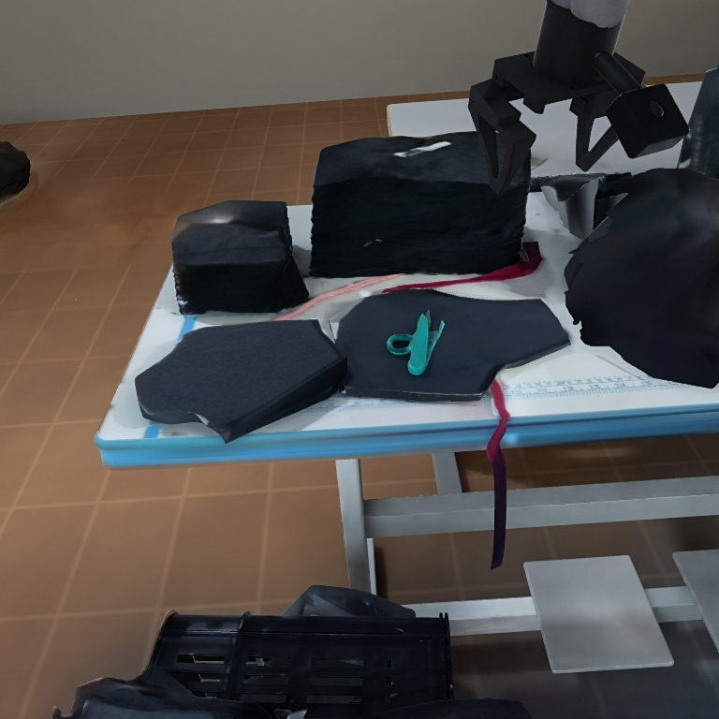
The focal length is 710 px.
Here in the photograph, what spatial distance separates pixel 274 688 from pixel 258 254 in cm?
47.8

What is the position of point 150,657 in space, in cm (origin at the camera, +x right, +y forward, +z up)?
(-22.1, 75.3, -31.5)

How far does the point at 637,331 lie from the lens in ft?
2.411

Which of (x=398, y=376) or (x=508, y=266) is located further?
(x=508, y=266)

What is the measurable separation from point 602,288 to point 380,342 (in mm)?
249

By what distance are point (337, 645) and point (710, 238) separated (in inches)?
22.60

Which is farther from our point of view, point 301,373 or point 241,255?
point 241,255

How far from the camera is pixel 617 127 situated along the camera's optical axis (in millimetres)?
497

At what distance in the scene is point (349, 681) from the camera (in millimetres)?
889

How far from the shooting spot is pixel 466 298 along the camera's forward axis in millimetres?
834

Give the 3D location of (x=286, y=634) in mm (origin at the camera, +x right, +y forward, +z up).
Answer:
(-79, 772, -298)

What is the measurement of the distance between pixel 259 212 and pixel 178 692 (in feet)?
1.895

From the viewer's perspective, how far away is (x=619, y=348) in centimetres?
73.1

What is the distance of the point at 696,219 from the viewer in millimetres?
740

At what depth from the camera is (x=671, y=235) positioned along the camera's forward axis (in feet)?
2.436

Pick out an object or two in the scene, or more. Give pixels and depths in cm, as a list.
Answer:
- dark red fabric strip (523,267): 89.8 cm
- black plastic crate (397,642): 76.4 cm
- teal thread snips (418,342): 75.1 cm

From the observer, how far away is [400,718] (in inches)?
26.87

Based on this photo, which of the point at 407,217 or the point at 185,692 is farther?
the point at 407,217
